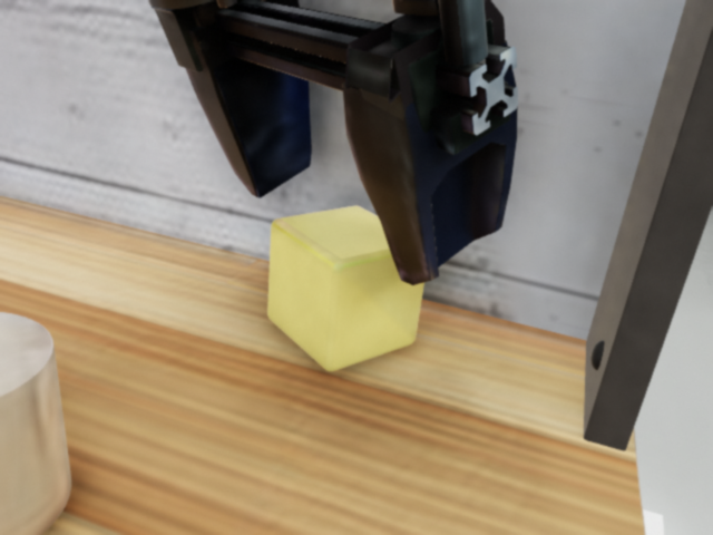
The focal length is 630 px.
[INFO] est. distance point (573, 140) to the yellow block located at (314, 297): 7.7 cm
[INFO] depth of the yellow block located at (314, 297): 14.8 cm
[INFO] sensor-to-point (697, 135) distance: 10.8 cm
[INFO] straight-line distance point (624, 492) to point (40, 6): 21.3 cm
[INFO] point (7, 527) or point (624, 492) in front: Point (7, 527)
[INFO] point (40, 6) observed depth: 19.8 cm
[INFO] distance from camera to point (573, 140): 15.9 cm
